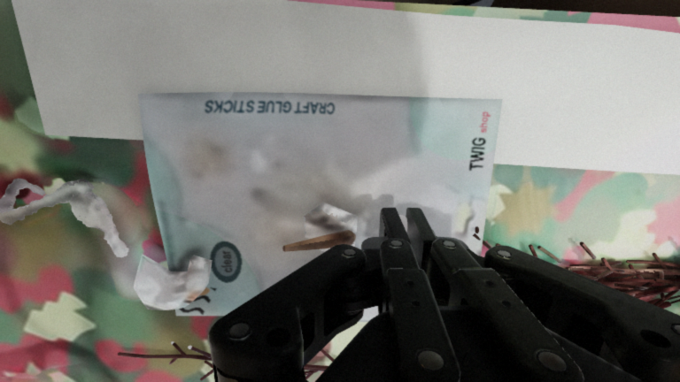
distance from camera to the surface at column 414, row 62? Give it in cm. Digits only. 17.7
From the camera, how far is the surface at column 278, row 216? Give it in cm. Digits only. 20.7
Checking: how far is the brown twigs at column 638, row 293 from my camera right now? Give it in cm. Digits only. 21.4
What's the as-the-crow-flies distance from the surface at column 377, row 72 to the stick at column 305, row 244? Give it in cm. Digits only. 9.8
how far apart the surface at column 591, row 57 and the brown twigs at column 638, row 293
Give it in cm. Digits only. 15.2
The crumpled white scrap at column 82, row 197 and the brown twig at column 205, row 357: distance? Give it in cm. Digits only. 13.6
